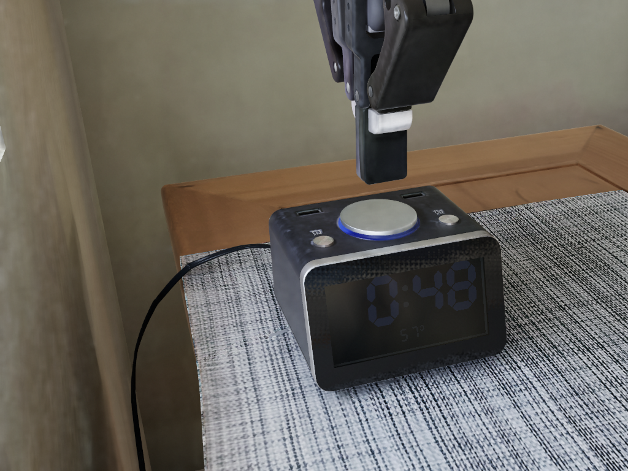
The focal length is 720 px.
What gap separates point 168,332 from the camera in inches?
38.49

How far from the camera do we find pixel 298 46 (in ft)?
2.82

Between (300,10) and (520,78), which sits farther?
(520,78)

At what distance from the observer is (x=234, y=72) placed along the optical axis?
0.85m

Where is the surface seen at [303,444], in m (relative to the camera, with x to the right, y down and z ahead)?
(-0.005, 0.091, 0.312)

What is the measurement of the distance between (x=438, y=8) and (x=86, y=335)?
0.40 metres

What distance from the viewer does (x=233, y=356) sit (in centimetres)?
37.2

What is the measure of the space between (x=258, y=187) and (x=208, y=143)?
317 millimetres

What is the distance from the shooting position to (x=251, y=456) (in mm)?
306

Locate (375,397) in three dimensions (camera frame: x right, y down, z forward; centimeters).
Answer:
(2.9, 7.6, 33.8)

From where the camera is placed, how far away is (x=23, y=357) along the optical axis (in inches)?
12.54

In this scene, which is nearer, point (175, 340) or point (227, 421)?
point (227, 421)

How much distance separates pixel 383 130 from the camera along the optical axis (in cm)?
32.0

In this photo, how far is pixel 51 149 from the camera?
518 mm

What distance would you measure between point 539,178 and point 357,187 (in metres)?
0.15

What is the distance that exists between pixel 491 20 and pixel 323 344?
698 millimetres

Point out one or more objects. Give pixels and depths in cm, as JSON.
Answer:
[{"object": "clock power cable", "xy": [180, 273], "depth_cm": 45.1}, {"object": "black alarm clock", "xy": [415, 292], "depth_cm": 33.5}]

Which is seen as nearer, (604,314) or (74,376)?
(604,314)
